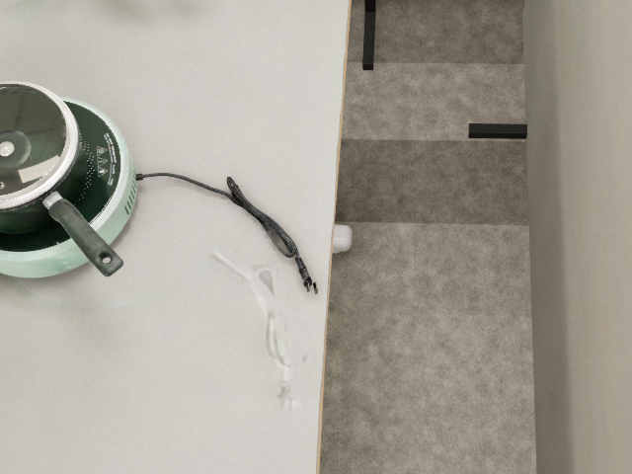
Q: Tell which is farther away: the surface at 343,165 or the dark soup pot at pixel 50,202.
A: the surface at 343,165
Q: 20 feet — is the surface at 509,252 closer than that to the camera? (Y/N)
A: Y
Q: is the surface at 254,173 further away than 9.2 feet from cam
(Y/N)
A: N
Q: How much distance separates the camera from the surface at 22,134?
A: 4.9 feet
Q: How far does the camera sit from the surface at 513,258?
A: 7.8 feet
